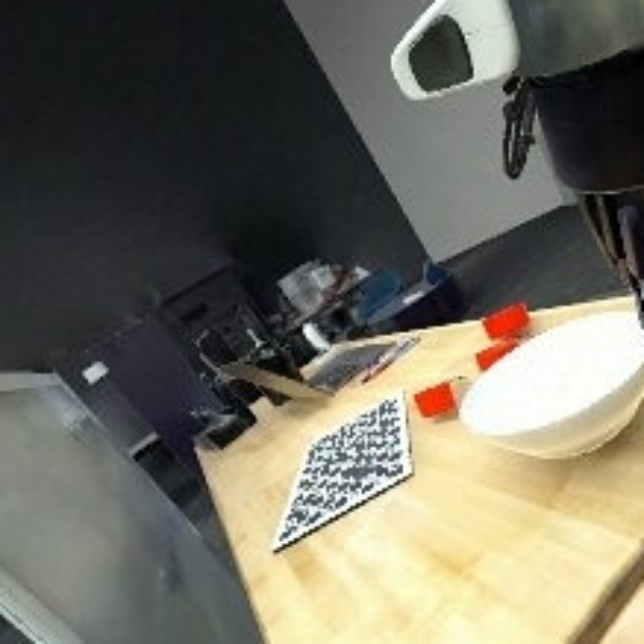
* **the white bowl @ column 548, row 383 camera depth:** 43 cm
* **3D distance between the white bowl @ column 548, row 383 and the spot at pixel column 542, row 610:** 23 cm
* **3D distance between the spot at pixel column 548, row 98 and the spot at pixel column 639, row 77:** 3 cm
